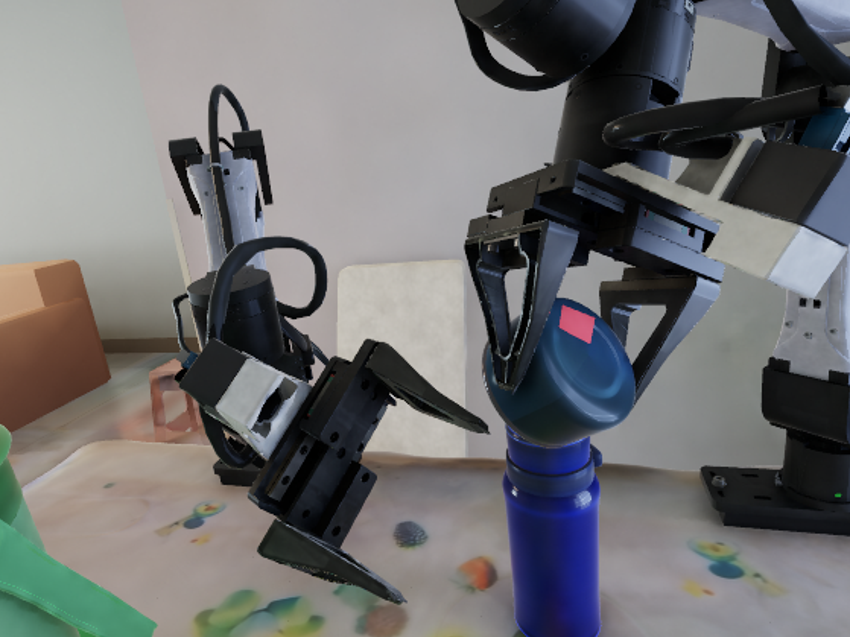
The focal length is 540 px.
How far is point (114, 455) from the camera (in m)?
0.867
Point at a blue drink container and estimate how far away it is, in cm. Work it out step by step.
Location: (549, 513)
Endpoints: (509, 545), (599, 545)
Apparent size = 599 - 509 = 90 px
Real size ≈ 6.8 cm
Distance = focal length · real size / apparent size = 540 · 6.8 / 90 = 40.8 cm
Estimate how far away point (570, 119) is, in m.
0.273
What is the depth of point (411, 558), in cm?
55.3
